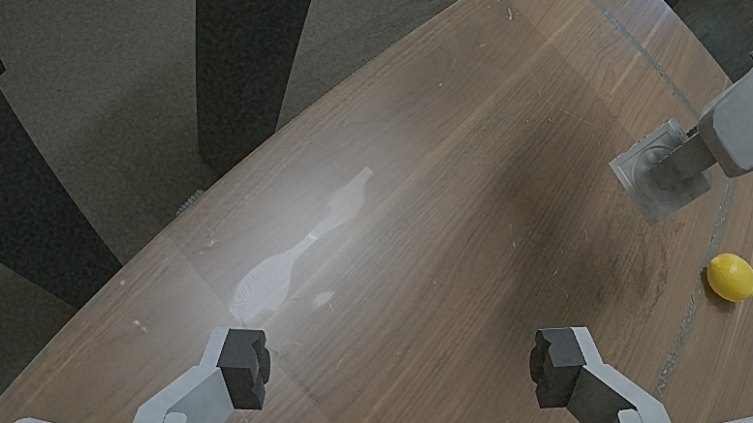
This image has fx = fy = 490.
1. How far should you strafe to line up with the spot at pixel (64,400) (centimeters)? Use signs: + is left.
24.2
2. Along the gripper's pointing direction, how far is the fingertip plane from the spot at pixel (64,400) (centimeters)?
8.3
3. What's the along-axis gap between the gripper tips and the spot at pixel (3,407) (centimeters)?
6.2
4. side-to-side offset of the spot at pixel (3,407) from fingertips
In centimeters, please. Positive means left.
29.2
